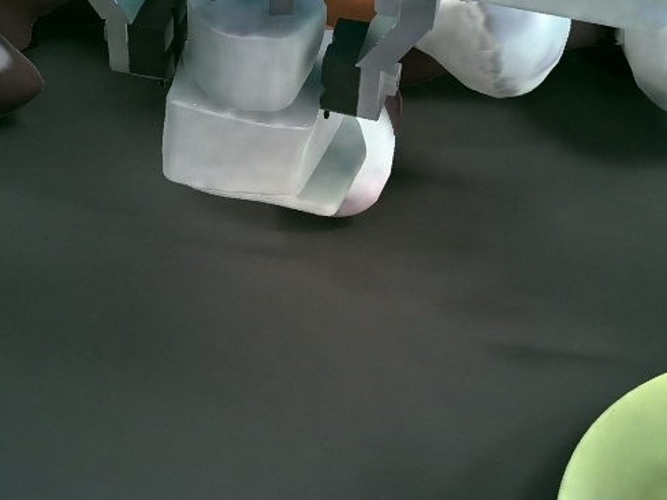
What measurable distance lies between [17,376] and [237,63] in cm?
13.1

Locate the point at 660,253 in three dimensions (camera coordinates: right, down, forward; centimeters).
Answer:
(11.2, 0.1, 51.1)

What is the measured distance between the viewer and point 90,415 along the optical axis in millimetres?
417

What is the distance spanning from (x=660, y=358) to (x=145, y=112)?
8.36 inches

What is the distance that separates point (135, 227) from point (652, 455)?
18.6 centimetres

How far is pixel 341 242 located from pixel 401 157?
0.06 meters

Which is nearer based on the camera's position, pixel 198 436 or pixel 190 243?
pixel 198 436

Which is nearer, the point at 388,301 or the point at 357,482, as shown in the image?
the point at 357,482

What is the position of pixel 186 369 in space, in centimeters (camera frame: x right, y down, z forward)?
(-4.3, 3.5, 43.7)

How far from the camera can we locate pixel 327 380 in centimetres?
43.9

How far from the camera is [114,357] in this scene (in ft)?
1.44

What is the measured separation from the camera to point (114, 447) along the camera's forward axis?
1.337 feet

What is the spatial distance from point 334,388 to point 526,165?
0.15 m

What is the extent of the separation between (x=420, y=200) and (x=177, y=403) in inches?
5.47

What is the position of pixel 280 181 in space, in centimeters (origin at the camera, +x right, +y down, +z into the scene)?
(-1.3, -1.7, 36.4)

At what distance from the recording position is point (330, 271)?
1.588ft

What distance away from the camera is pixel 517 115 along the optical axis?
0.58 meters

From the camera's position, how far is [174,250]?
485mm

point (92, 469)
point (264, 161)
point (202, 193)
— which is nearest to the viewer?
point (264, 161)

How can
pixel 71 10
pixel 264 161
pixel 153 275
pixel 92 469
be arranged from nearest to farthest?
1. pixel 264 161
2. pixel 92 469
3. pixel 153 275
4. pixel 71 10

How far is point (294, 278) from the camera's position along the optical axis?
479 mm

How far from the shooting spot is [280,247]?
1.614 ft

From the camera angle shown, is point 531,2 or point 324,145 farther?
point 324,145
